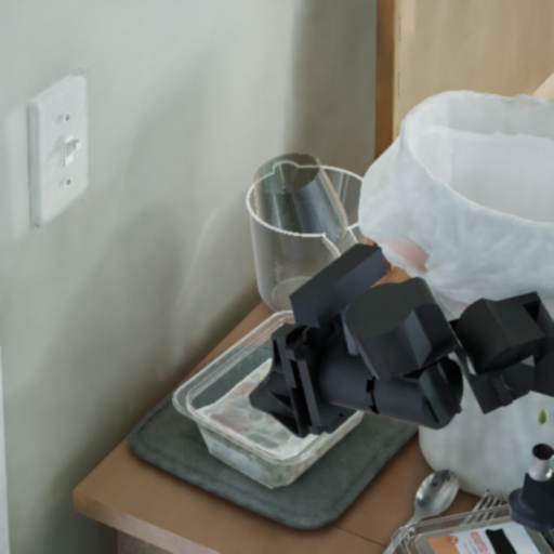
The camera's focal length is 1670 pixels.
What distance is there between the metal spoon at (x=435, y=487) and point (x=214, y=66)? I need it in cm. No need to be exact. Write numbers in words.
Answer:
Forty-four centimetres
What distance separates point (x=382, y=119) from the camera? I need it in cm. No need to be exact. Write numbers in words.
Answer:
One hundred seventy-two centimetres
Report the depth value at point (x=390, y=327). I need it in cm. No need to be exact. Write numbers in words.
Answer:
One hundred twenty-six centimetres
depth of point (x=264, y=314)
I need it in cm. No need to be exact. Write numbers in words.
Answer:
One hundred seventy-four centimetres
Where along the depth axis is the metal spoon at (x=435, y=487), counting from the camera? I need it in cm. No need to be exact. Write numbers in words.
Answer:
One hundred fifty-two centimetres
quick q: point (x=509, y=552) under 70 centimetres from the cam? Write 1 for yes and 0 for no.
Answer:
0
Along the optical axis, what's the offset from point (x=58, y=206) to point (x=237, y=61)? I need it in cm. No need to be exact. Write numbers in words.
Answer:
Twenty-four centimetres
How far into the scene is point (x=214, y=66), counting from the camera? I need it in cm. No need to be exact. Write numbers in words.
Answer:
One hundred fifty-six centimetres
